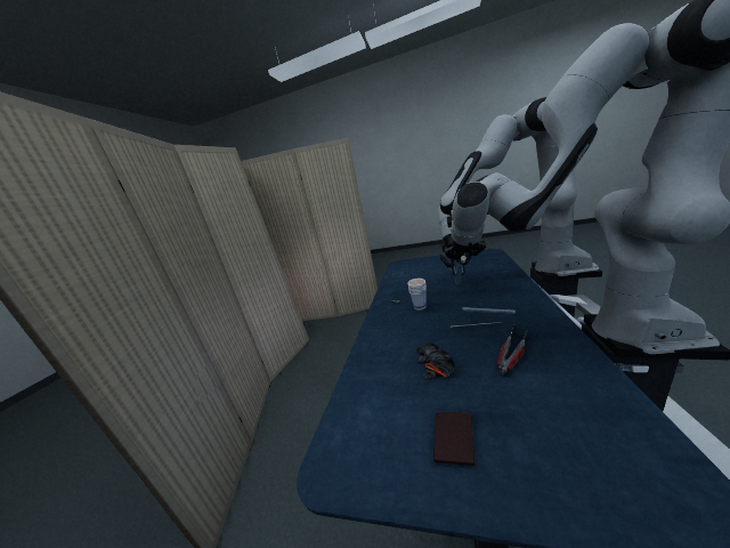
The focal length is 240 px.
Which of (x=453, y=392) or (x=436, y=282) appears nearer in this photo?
(x=453, y=392)

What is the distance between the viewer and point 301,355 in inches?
84.34

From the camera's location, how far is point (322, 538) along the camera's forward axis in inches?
38.17

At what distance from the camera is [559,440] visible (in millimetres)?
475

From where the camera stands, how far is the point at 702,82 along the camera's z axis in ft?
1.468

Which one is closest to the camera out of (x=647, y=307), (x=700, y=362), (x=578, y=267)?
(x=647, y=307)

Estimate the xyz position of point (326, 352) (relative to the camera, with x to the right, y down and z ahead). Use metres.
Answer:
(-0.340, 0.696, 2.115)

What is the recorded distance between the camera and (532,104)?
0.852 m

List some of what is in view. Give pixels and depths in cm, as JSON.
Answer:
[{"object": "gray glove", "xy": [439, 361], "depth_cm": 70.8}]

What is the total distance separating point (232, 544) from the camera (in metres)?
1.010

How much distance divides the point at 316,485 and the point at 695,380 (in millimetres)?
2000

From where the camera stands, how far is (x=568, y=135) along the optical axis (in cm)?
51.6

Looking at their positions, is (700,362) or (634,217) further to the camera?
(700,362)

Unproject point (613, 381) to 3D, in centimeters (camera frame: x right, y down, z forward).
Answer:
(58.9, 25.6, 56.4)

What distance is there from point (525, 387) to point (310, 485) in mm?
545

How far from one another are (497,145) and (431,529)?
1124 millimetres

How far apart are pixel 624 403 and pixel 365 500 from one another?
0.583 meters

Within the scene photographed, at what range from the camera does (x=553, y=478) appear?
1.381 feet
